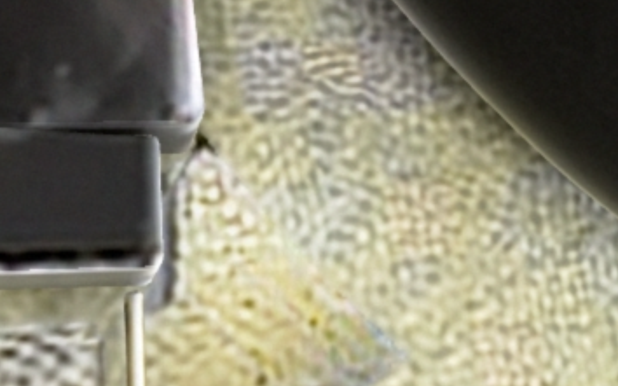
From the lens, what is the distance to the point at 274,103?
15.2 centimetres

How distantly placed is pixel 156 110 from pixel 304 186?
3.1 cm

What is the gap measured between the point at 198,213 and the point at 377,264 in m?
0.03

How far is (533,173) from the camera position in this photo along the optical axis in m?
0.16

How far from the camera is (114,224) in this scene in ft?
0.41

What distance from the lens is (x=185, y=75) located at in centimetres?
13.0

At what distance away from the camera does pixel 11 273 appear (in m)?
0.12

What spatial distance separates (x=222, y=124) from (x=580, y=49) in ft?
0.18

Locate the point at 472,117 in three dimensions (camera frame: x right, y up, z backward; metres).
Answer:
(0.027, 0.013, -0.161)

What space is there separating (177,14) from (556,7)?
51mm

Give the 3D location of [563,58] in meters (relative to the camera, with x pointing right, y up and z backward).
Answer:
(0.034, 0.018, -0.127)

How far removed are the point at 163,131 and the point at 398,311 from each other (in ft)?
0.15

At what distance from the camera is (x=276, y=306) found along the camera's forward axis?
0.474 feet

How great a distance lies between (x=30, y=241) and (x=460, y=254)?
0.224ft

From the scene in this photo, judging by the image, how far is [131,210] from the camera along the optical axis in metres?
0.13

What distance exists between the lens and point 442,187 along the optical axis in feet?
0.51

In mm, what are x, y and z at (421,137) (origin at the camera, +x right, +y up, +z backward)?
(19, 9, -157)

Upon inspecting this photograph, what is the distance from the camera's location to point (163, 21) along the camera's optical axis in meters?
0.13
